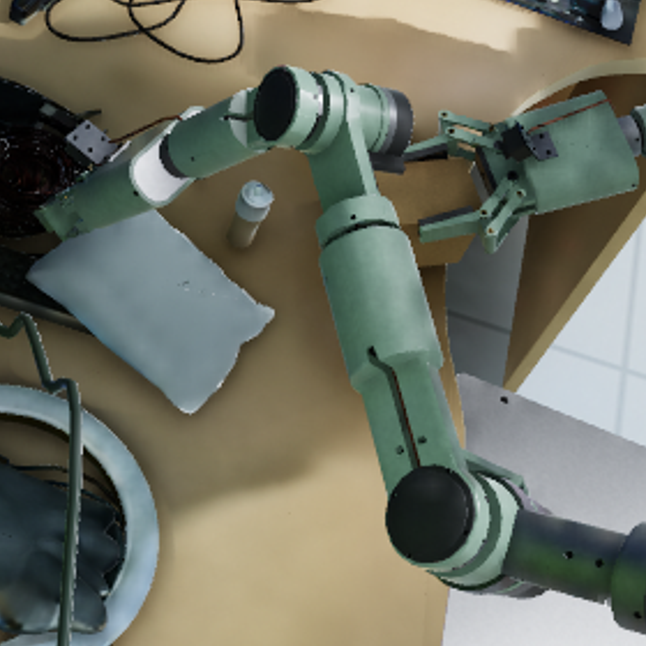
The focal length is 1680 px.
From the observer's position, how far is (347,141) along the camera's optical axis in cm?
115.4

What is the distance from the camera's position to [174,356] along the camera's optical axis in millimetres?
1445

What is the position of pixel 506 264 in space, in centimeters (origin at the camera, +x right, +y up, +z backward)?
(28.0, 9.1, -261.0)

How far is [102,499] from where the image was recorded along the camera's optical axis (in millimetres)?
1378

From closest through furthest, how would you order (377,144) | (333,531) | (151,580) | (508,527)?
(508,527), (377,144), (151,580), (333,531)

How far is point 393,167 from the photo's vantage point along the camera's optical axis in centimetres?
119.7

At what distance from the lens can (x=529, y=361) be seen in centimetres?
241.3

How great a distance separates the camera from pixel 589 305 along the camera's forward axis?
2.610 meters

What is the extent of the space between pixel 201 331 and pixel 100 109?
25.9 centimetres

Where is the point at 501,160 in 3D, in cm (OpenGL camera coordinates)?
(16.0, 14.6, -152.3)

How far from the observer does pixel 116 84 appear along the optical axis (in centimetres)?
161.6

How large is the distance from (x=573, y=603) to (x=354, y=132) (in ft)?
2.935

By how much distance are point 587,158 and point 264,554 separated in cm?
45.4

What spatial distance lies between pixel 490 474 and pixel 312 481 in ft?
1.207

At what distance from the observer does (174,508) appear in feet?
4.583

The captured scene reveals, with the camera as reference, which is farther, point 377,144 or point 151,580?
point 151,580

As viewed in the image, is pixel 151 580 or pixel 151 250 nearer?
pixel 151 580
